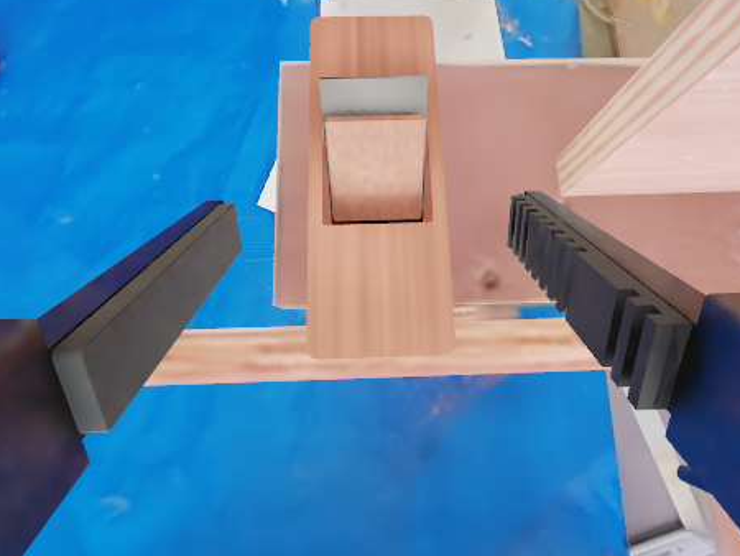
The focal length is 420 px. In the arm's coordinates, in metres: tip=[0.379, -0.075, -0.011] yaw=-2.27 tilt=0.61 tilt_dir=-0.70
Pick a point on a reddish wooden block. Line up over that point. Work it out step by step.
Reddish wooden block: at (374, 155)
Where the gripper would land: (376, 245)
Offset right in the picture ≈ 0.000 m
Offset up in the picture ≈ 0.026 m
Picture right, in the arm's axes = (cos(yaw), sin(yaw)) = (cos(-2.27), sin(-2.27)) = (-0.644, -0.765)
Picture up, in the arm's axes = (-sin(yaw), cos(yaw)) = (0.765, -0.644)
Move = offset right · picture right + offset up · picture up = 0.000 · (-0.644, -0.765) + 0.026 · (0.765, -0.644) = (0.020, -0.017) m
Goal = tip + move = (0.379, -0.075) + (0.020, -0.017) = (0.399, -0.092) m
Distance to move = √(0.020² + (-0.017)²) = 0.026 m
Lined up to begin with (within 0.02 m)? 0.026 ≥ 0.02, so no
